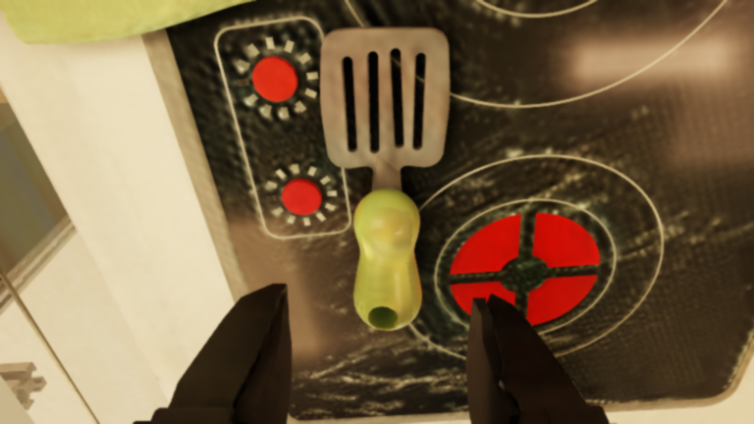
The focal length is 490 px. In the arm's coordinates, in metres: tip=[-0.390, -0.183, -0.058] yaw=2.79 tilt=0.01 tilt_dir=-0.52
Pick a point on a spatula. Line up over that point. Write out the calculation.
Spatula: pixel (378, 222)
Where the gripper would land: (379, 261)
Error right in the picture ≈ -0.001 m
Error up in the picture ≈ 0.014 m
Picture right, in the arm's axes = (cos(yaw), sin(yaw)) = (cos(2.79), sin(2.79)) = (-0.939, 0.344)
Picture up, in the arm's axes = (-sin(yaw), cos(yaw)) = (-0.344, -0.939)
Move = error right × picture right + error up × picture up = -0.001 × (-0.939, 0.344) + 0.014 × (-0.344, -0.939) = (-0.004, -0.013) m
Goal = tip + move = (-0.390, -0.183) + (-0.004, -0.013) = (-0.394, -0.196) m
Distance to move = √((-0.004)² + (-0.013)²) = 0.014 m
Lined up already (within 0.02 m)? 0.014 < 0.02, so yes
